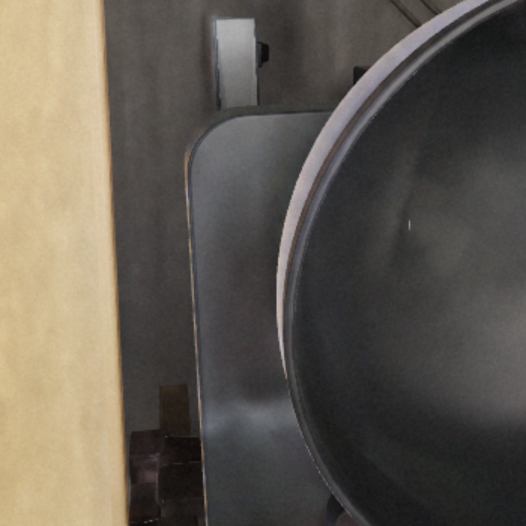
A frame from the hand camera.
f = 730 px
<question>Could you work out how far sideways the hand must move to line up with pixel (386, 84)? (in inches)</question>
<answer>Approximately 1.0 inches to the right.</answer>
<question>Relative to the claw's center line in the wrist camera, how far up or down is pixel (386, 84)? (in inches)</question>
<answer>Roughly 2.2 inches up.</answer>
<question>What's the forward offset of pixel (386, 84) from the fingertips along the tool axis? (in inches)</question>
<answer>Looks like 2.4 inches.</answer>
